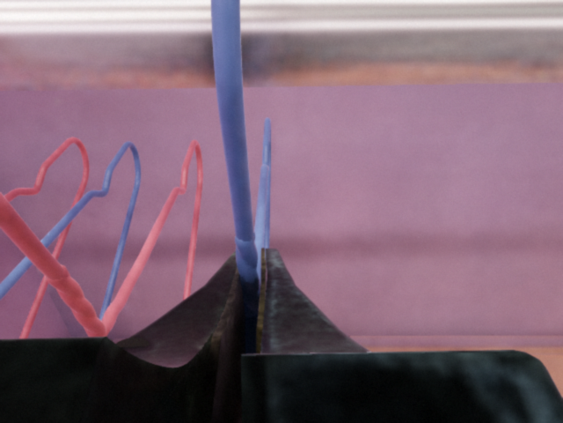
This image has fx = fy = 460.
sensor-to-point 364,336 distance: 0.68 m
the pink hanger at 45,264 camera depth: 0.11 m
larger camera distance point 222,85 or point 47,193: Point 47,193
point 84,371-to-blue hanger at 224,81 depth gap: 0.04 m
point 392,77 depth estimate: 0.09 m
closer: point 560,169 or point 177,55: Point 177,55
